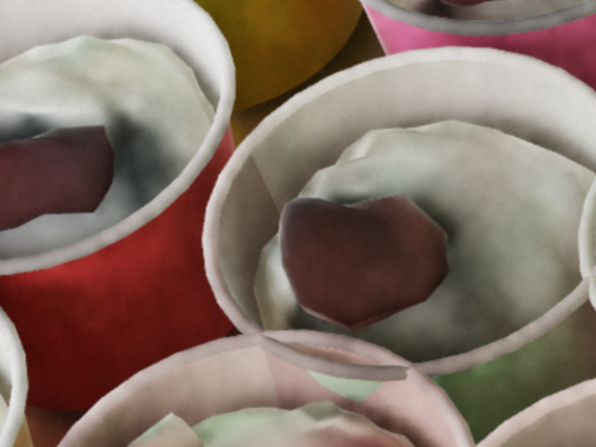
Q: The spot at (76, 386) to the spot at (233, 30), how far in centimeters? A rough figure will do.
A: around 9 cm
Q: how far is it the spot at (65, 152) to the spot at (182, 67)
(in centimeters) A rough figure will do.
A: around 5 cm
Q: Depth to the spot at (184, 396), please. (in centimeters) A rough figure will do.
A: around 65 cm
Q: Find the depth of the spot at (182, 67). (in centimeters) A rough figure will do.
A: around 73 cm
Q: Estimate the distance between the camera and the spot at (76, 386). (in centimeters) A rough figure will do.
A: around 72 cm
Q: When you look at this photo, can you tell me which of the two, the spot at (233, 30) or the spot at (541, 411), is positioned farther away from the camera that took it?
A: the spot at (233, 30)
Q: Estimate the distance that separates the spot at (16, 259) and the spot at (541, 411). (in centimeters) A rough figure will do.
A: around 12 cm
